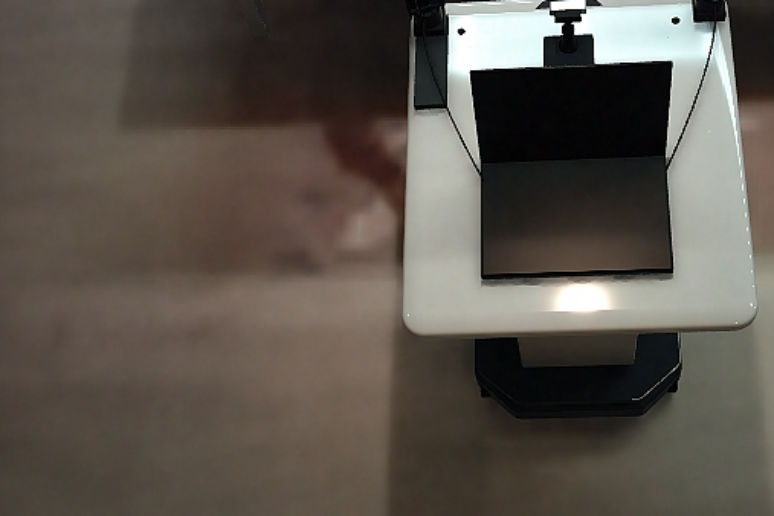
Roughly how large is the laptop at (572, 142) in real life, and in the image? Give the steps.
Real span ≈ 40.5 cm
Edges: (570, 65), (578, 276)
Span in pixels = sqrt((578 - 570)^2 + (276 - 65)^2) = 211 px
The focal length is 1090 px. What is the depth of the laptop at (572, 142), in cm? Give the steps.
Distance from the camera = focal length * real span / span in pixels = 1090 * 40.5 / 211 = 209.2 cm
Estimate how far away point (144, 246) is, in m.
3.101
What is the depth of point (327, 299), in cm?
299.2
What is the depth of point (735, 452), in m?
2.741
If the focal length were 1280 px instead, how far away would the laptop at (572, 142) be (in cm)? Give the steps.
Distance from the camera = focal length * real span / span in pixels = 1280 * 40.5 / 211 = 245.7 cm
